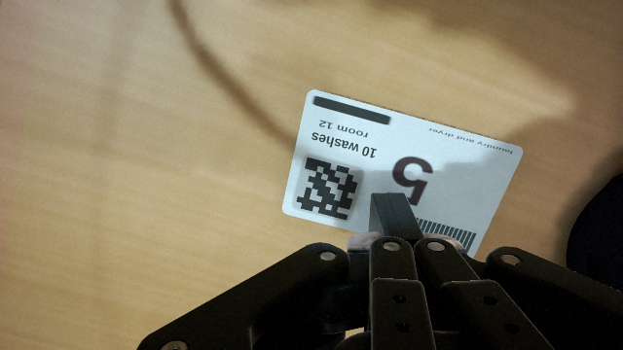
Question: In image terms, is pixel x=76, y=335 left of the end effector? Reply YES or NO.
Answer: YES

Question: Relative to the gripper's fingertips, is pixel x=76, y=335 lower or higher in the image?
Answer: lower

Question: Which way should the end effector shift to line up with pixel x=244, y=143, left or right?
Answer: left

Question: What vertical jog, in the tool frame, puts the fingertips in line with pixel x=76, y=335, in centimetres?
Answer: down 7.2 centimetres

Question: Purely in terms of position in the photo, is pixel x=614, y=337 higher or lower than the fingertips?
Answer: lower

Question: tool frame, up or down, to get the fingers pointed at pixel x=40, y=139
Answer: up

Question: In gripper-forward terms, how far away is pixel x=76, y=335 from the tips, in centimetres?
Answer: roughly 1.9 centimetres

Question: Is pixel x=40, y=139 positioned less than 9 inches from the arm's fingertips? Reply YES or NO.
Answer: YES

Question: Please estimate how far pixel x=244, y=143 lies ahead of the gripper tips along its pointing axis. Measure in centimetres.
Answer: roughly 1.9 centimetres

